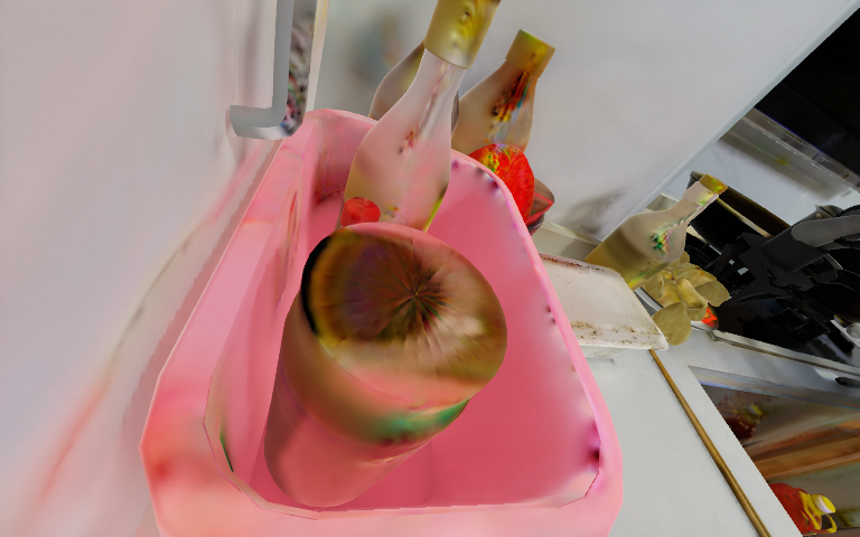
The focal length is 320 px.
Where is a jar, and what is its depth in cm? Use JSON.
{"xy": [441, 333], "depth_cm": 11.5}
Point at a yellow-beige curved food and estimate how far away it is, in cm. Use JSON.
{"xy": [686, 269], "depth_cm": 55.7}
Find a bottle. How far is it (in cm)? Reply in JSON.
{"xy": [628, 243], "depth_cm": 44.6}
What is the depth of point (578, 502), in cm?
11.2
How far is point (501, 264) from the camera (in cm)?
23.6
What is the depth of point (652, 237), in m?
0.426
